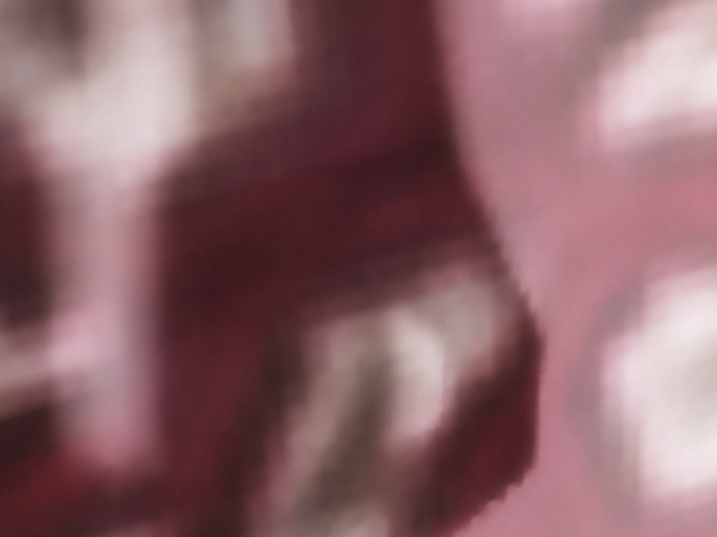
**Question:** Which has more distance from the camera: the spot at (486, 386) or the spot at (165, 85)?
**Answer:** the spot at (486, 386)

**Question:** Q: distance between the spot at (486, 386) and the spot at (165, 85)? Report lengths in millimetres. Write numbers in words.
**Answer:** forty-two millimetres

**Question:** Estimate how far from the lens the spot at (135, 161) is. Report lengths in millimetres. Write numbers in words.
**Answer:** one hundred twenty-seven millimetres

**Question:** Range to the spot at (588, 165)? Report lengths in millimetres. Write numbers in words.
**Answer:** one hundred forty-four millimetres

